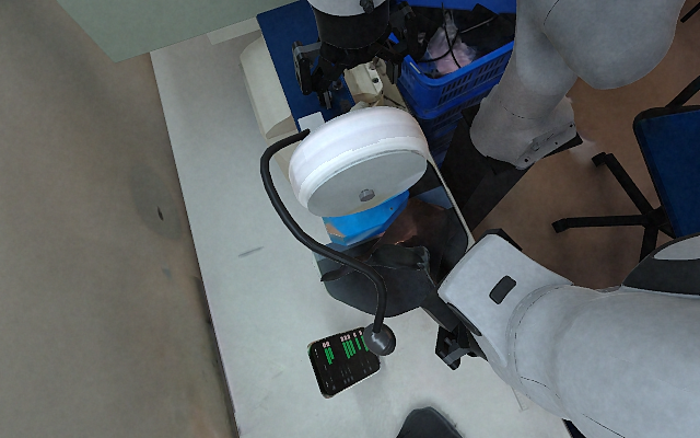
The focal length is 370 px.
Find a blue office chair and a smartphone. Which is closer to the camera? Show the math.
Blue office chair: pixel (671, 148), depth ≈ 98.5 cm
Smartphone: pixel (335, 371), depth ≈ 55.0 cm
Comparison: 55.0 < 98.5
Closer: smartphone
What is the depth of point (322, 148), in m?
0.31
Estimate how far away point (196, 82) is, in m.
0.91
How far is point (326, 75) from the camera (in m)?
0.42
